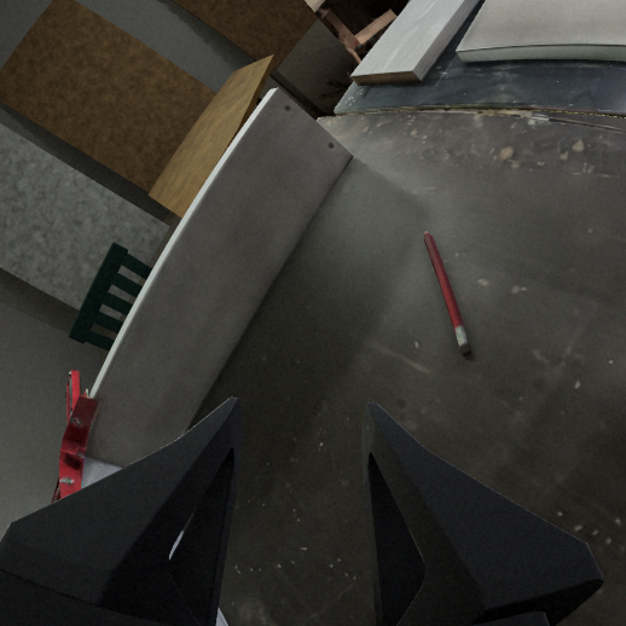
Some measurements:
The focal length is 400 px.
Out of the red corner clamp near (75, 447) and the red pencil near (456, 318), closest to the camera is the red pencil.
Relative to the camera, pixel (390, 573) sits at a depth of 8.0 cm.
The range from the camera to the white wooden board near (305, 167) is 41.4 cm.
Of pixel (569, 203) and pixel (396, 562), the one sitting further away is pixel (569, 203).
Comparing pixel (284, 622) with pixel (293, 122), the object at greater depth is pixel (293, 122).
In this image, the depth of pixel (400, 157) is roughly 38.2 cm.
